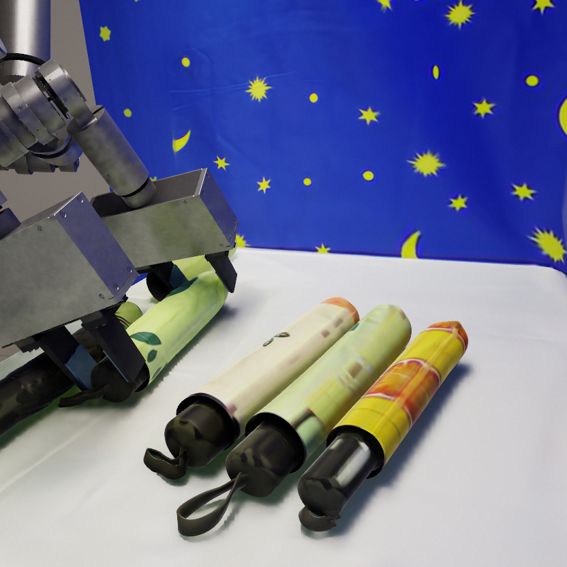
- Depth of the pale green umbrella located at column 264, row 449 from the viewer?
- Approximately 371 mm.
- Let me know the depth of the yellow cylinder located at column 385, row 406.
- About 403 mm from the camera.
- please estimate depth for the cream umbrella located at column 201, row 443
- I'd say 389 mm.
